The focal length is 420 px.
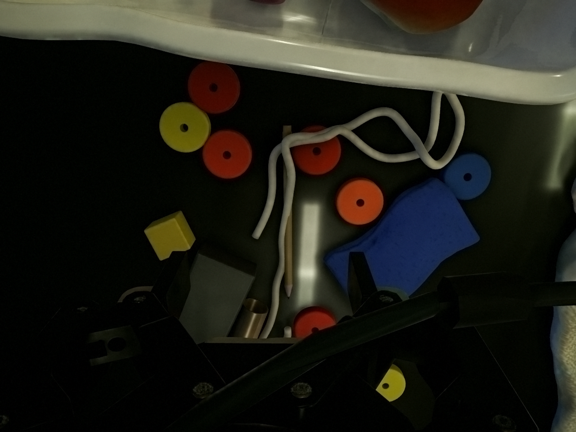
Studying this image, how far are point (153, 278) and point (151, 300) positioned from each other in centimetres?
21.7

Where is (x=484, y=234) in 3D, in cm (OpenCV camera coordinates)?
(16.3, 1.5, 34.7)

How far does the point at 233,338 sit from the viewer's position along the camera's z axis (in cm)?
13.6

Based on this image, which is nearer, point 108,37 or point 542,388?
point 108,37

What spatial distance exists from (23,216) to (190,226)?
5.32 inches

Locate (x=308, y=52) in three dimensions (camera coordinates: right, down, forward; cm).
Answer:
(1.0, -8.3, 21.3)

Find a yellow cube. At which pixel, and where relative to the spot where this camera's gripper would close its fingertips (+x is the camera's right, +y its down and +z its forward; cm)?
[168, 227], offset (-8.3, -1.3, 11.2)

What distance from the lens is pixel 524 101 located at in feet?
0.730

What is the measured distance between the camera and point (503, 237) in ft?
1.141

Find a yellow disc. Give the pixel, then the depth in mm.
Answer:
[174,137], 312 mm

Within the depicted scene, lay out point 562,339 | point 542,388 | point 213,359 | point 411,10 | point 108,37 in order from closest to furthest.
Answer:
point 213,359 < point 108,37 < point 411,10 < point 562,339 < point 542,388

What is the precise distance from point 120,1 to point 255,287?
239 millimetres

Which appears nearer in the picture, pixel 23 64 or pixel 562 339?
pixel 23 64

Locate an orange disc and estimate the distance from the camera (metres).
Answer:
[363, 213], 0.330 metres

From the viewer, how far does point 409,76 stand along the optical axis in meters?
0.216

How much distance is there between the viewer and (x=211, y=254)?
329mm

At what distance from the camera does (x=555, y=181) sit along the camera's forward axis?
334 mm

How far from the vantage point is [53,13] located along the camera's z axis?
0.207m

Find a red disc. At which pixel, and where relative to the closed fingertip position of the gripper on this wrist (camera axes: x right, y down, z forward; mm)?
(205,99), offset (-50, -107, 96)

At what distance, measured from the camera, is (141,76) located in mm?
309

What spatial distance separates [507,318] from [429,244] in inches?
9.71
